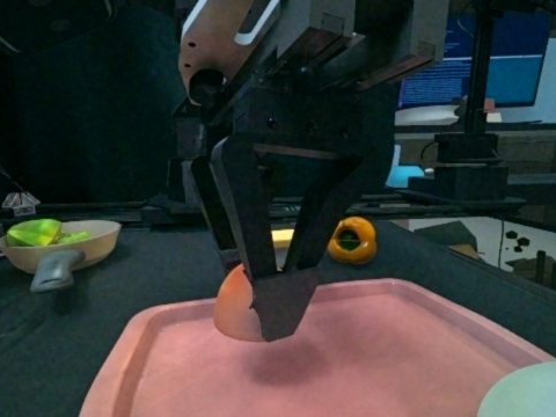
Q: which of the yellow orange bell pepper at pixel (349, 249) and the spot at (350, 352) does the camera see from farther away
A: yellow orange bell pepper at pixel (349, 249)
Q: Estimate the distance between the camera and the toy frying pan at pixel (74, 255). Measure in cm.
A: 25.4
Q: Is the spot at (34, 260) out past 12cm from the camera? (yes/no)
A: yes
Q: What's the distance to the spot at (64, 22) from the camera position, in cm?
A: 10.4
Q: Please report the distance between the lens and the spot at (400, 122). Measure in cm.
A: 108.2
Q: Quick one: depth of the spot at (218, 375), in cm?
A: 14.7
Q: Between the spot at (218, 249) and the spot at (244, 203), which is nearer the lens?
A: spot at (244, 203)
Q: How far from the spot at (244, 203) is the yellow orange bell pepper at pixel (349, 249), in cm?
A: 24.6
